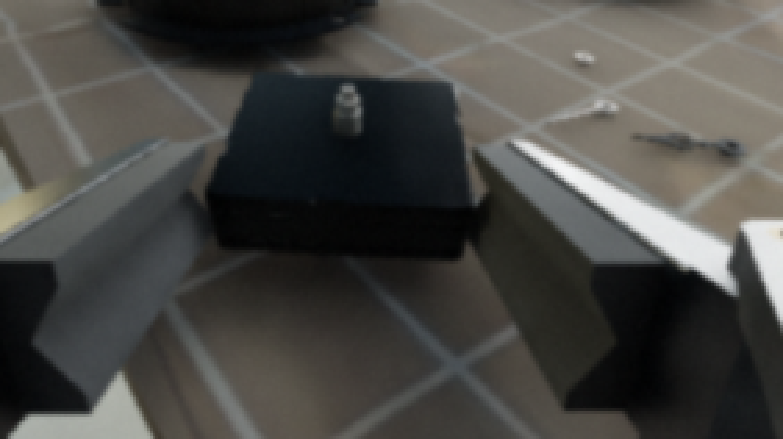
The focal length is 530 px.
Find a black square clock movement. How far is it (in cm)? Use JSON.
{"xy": [273, 184], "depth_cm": 11.0}
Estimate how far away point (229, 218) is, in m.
0.110
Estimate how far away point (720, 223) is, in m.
0.149
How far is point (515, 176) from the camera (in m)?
0.087
